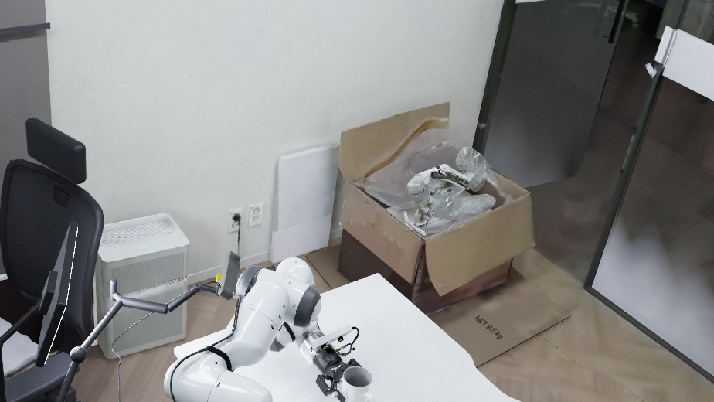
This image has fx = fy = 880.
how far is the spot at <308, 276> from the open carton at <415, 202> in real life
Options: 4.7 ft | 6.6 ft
6.6 ft
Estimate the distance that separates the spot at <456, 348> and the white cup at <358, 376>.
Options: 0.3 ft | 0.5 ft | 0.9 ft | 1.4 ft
1.4 ft
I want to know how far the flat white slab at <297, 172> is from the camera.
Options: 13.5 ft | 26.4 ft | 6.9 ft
13.5 ft
